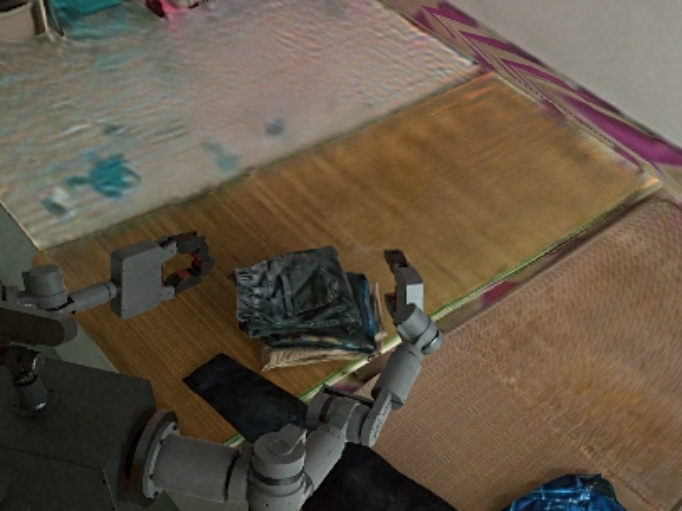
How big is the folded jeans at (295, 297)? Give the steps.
Actual size: about 32.2 cm
Endpoints: (235, 310), (350, 286)
Apparent size = sqrt((350 - 235)^2 + (310 - 286)^2) = 117 px
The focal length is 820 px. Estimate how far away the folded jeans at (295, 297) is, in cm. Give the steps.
Distance = focal length * actual size / apparent size = 820 * 32.2 / 117 = 225.7 cm
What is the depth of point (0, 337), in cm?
121.9
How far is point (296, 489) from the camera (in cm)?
135.7
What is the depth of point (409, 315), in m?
1.773
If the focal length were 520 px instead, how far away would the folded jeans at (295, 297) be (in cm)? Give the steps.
Distance = focal length * actual size / apparent size = 520 * 32.2 / 117 = 143.1 cm
